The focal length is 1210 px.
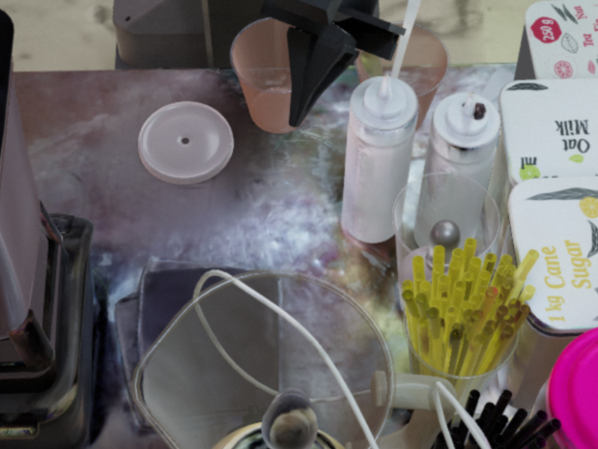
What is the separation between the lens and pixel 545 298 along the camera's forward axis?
0.948 meters

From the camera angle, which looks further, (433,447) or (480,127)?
(480,127)

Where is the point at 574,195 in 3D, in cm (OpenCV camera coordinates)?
(22.6, -2.4, 99.6)

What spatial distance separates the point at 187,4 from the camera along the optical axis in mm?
2149

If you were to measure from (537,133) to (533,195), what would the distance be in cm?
8.3

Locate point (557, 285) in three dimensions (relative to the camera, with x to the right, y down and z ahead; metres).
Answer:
(0.204, 0.048, 0.954)

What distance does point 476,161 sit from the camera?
1.049 m

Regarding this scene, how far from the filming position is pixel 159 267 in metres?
1.188

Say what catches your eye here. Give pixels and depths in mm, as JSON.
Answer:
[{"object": "yellow straws", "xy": [472, 333], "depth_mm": 914}, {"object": "black straws", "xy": [489, 418], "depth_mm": 931}, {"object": "white lid", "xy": [166, 122], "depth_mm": 1269}]

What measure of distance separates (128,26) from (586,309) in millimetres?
1404

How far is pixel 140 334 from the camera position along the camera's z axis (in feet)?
3.754

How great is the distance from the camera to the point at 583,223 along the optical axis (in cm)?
98.3

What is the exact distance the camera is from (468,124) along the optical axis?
1.023 m

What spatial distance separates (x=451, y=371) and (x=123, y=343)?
334 mm

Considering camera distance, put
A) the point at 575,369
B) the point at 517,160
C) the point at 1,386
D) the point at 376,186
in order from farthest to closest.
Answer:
1. the point at 376,186
2. the point at 517,160
3. the point at 1,386
4. the point at 575,369

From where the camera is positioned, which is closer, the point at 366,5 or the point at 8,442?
the point at 366,5

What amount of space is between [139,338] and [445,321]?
13.00 inches

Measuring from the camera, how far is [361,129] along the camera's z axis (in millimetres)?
1045
